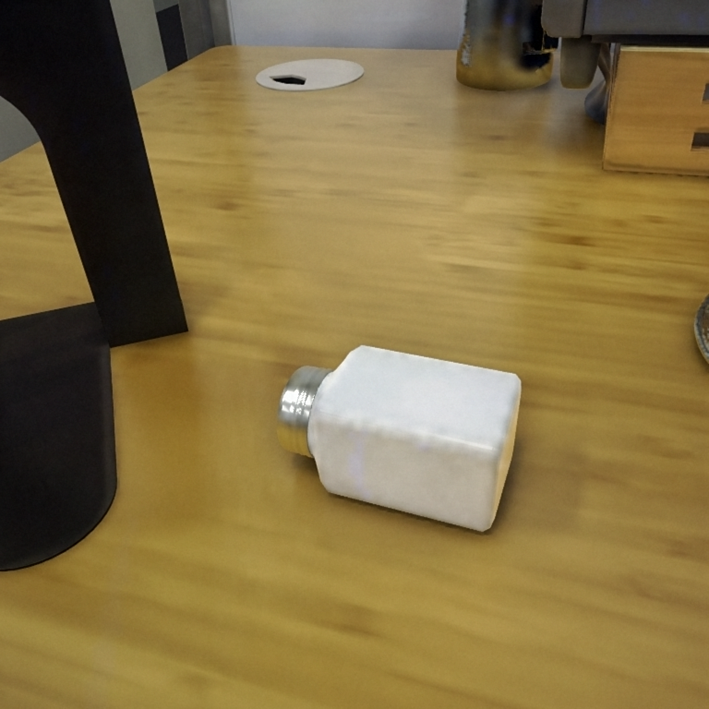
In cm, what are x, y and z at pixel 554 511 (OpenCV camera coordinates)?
(5.9, 4.7, 20.7)

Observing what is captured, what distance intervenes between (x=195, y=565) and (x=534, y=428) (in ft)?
0.387

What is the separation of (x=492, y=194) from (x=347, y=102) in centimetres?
19.8

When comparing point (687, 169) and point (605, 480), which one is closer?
point (605, 480)

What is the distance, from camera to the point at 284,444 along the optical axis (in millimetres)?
216

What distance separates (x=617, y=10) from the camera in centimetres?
35.5

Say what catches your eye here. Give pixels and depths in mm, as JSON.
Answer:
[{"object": "white small bottle", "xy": [375, 443], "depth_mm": 194}]

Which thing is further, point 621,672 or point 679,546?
point 679,546

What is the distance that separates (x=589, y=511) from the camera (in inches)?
8.13

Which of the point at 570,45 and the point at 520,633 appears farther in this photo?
the point at 570,45

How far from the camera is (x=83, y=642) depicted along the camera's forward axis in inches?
7.18

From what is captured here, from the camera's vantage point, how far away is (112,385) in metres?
0.268

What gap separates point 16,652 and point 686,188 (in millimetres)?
371

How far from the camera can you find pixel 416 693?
16.6 centimetres

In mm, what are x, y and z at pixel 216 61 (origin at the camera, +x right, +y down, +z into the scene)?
(-130, -275, 653)

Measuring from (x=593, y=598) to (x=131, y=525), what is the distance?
13.5 cm

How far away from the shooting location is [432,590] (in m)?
0.188

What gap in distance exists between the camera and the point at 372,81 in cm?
57.2
